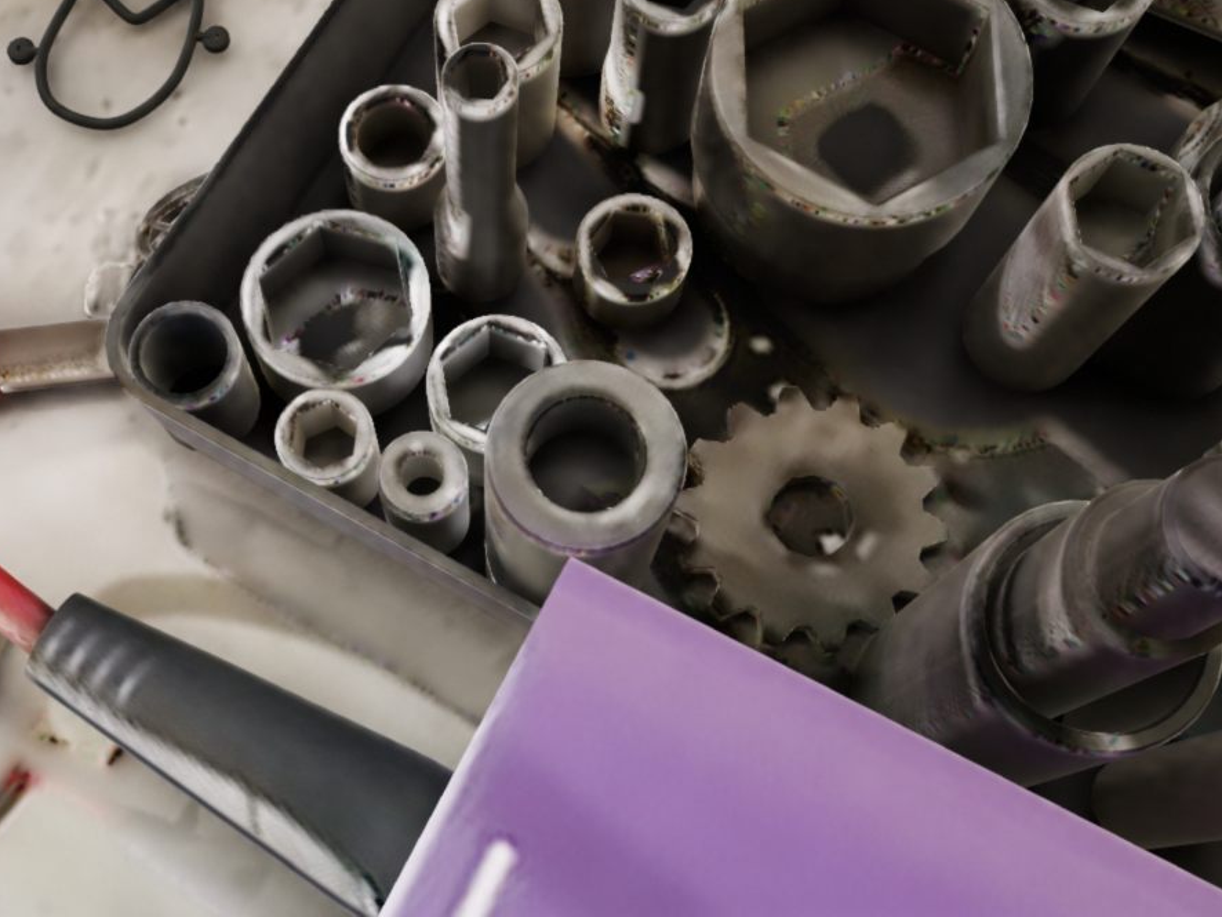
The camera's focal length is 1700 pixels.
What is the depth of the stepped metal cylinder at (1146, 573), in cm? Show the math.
Real span ≈ 2.3 cm
Edges: (1110, 488), (1184, 661)
Span in the image = √((1184 − 1110)² + (661 − 488)²) = 188 px
Depth = focal length × real span ÷ span in the image = 1700 × 2.3 ÷ 188 = 20.8 cm
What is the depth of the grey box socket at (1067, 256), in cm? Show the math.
Real span ≈ 2.4 cm
Edges: (1031, 219), (1128, 317)
Span in the image = √((1128 − 1031)² + (317 − 219)²) = 138 px
Depth = focal length × real span ÷ span in the image = 1700 × 2.4 ÷ 138 = 29.6 cm
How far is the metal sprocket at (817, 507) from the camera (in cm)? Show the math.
Real span ≈ 5.0 cm
Edges: (713, 596), (907, 431)
Span in the image = √((907 − 713)² + (596 − 431)²) = 255 px
Depth = focal length × real span ÷ span in the image = 1700 × 5.0 ÷ 255 = 33.3 cm
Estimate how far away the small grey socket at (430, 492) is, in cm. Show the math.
Real span ≈ 1.6 cm
Edges: (379, 492), (468, 492)
Span in the image = 468 − 379 = 89 px
Depth = focal length × real span ÷ span in the image = 1700 × 1.6 ÷ 89 = 30.6 cm
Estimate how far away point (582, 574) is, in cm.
16.3
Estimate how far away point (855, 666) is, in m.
0.32
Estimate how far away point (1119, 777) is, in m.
0.30
